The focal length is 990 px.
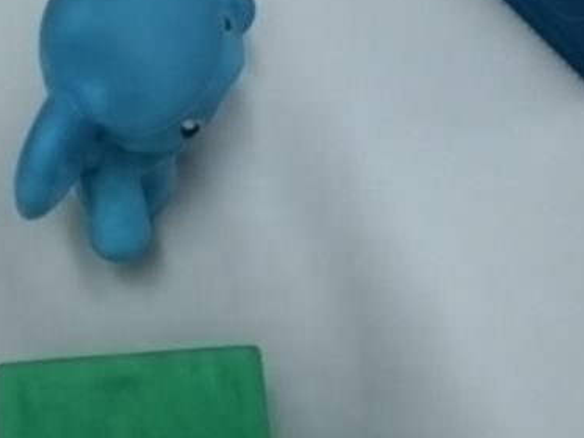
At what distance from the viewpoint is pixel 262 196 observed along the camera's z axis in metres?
0.264

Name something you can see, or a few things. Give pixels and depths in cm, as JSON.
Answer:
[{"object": "blue toy", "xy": [111, 111], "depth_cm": 18.4}]

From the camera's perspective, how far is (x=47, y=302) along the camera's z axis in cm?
25.2

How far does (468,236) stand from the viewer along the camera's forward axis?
0.877 ft

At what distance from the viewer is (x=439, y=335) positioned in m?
0.260

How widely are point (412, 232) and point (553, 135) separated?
0.048 meters

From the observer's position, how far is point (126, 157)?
21.9cm

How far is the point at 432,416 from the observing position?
0.255 m

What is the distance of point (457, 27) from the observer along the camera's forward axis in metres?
0.282

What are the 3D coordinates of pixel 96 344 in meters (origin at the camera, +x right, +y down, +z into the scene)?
(-0.050, 0.032, 0.250)

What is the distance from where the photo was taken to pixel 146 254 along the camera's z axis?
257 millimetres

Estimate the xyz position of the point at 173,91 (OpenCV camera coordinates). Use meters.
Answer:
(-0.023, -0.024, 0.186)
